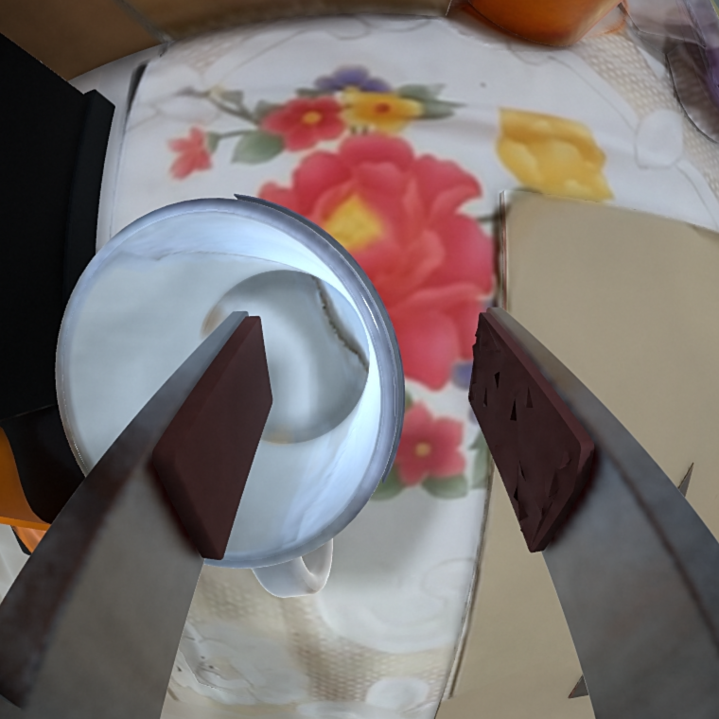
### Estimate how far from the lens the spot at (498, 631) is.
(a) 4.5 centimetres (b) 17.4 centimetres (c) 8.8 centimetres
(b)

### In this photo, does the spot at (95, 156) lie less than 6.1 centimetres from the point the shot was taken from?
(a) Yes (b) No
(b)

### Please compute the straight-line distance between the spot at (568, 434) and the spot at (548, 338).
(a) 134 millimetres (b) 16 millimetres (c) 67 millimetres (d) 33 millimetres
(a)

